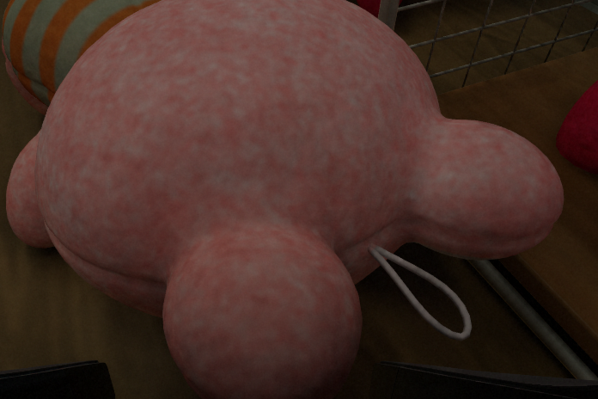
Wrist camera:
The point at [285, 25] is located 70 mm from the end effector's fingertips.
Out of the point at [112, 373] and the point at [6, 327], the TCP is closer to the point at [112, 373].
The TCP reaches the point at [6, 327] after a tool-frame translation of 75 mm to the left, 25 mm down and 39 mm forward.
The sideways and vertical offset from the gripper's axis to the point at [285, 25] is 10 mm to the right and 62 mm up.
